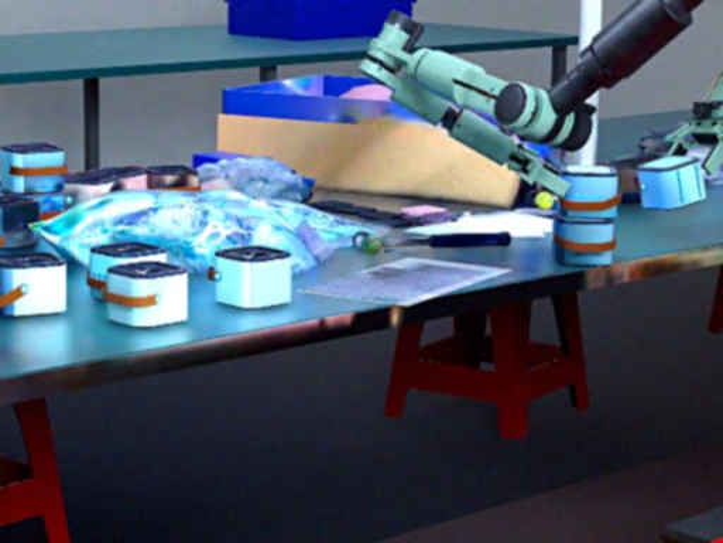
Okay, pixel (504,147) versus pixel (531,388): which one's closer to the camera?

pixel (504,147)

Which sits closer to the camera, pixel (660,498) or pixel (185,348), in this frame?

pixel (185,348)

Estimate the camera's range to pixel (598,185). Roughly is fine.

about 3.1m

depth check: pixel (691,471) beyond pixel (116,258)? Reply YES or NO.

YES

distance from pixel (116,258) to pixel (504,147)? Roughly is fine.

about 0.6m

